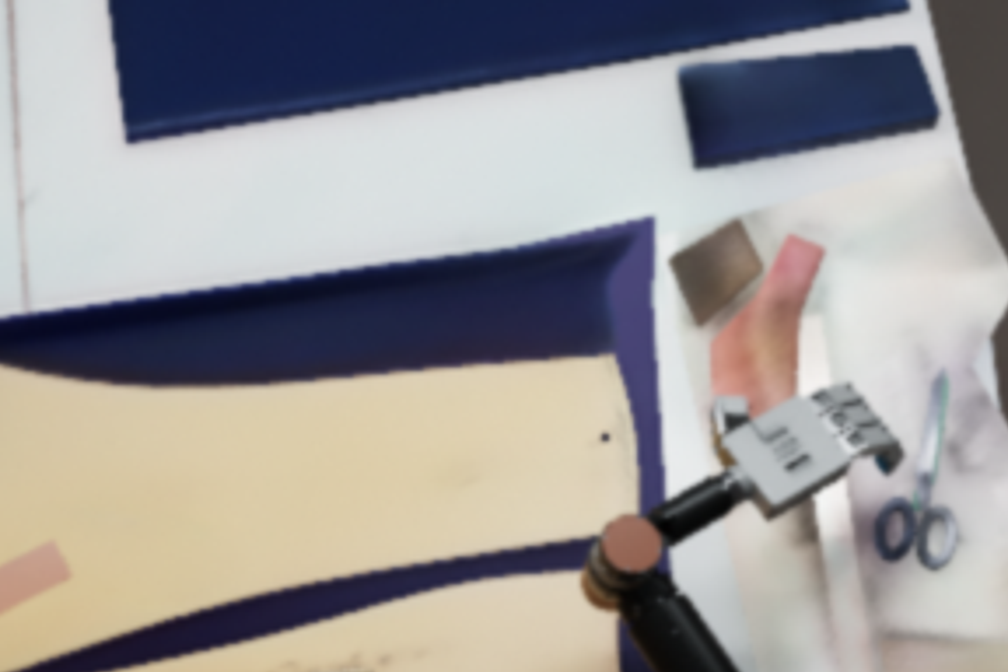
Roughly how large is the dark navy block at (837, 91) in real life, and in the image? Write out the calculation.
Actual size ≈ 32.6 cm
Opposite edges: (682, 119), (927, 76)
Size in the image = √((927 - 682)² + (119 - 76)²) = 249 px
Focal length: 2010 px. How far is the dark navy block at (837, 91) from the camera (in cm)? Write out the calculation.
Distance = focal length · actual size / size in the image = 2010 · 32.6 / 249 = 263.2 cm
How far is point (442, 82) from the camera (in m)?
2.598
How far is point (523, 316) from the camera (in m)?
2.501
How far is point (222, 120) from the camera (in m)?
2.561
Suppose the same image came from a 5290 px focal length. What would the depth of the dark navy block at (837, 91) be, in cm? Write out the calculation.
Distance = focal length · actual size / size in the image = 5290 · 32.6 / 249 = 692.6 cm
